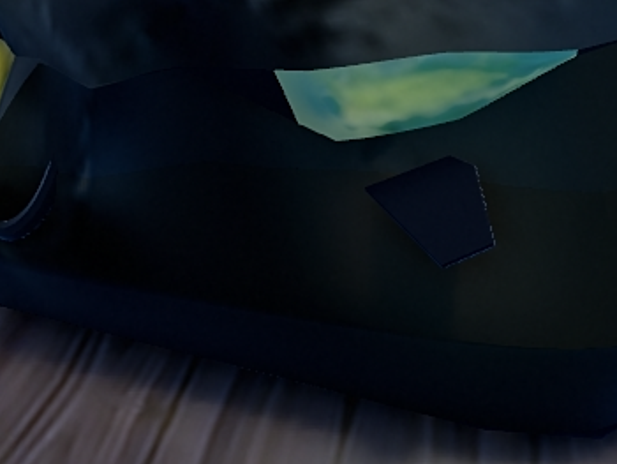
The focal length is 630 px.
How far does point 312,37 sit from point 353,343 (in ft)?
0.360

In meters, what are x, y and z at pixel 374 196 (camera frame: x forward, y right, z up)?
(0.200, 0.020, 0.012)

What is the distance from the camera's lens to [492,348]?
0.217m

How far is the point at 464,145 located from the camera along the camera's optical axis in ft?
0.632

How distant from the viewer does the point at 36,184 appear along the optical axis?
9.07 inches

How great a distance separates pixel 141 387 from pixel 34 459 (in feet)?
0.154

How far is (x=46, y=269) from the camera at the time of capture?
0.796ft

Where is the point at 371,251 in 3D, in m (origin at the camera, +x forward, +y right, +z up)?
(0.210, 0.019, -0.005)

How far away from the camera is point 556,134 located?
0.608 ft

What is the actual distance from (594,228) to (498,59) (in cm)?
6.0

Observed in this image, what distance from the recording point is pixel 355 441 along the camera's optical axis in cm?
25.3

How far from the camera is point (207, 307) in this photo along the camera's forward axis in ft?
0.774

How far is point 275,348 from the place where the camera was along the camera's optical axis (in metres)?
0.249

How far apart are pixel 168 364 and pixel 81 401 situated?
0.122 ft

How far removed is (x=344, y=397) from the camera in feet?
0.869

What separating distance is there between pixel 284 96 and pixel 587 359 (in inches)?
5.03

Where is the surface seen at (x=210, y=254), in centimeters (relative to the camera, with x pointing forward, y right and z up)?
(22.1, -3.5, -0.7)
